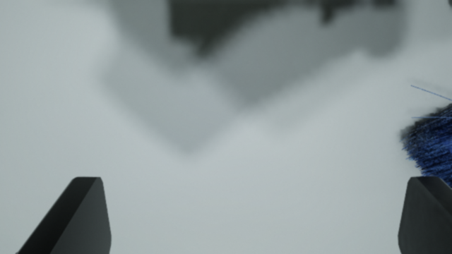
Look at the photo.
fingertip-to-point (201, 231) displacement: Left: 25 millimetres / down: 122 millimetres / forward: 150 millimetres
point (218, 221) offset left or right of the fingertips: Left: 13 millimetres
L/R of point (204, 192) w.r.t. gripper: Left
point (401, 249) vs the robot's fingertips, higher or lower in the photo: Lower
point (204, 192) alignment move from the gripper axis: Left: 23 millimetres / down: 89 millimetres
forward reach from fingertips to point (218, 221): 149 millimetres
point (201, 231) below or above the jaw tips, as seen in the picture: Below
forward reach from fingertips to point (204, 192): 149 millimetres
